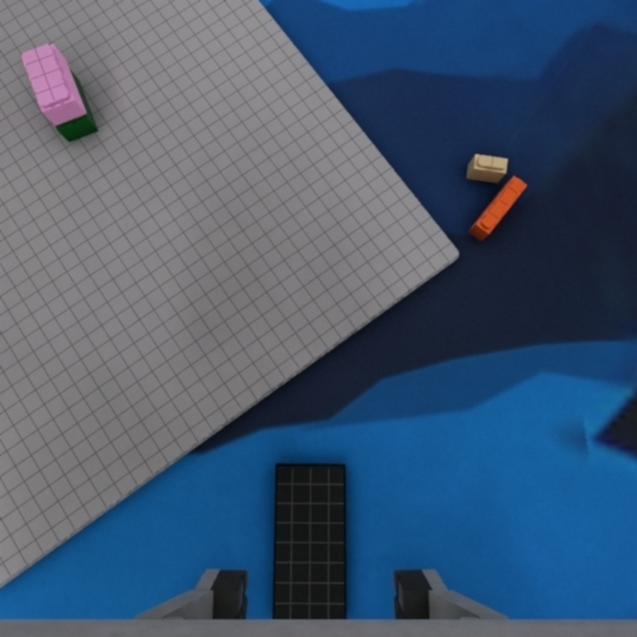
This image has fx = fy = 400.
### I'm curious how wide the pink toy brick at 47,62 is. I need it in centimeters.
1.9 cm

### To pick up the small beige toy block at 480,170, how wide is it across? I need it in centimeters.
1.8 cm

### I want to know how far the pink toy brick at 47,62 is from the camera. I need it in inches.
7.3 in

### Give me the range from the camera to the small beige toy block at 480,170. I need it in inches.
7.7 in

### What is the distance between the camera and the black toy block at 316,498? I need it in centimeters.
17.7 cm

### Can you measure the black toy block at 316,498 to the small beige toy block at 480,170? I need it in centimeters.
17.2 cm

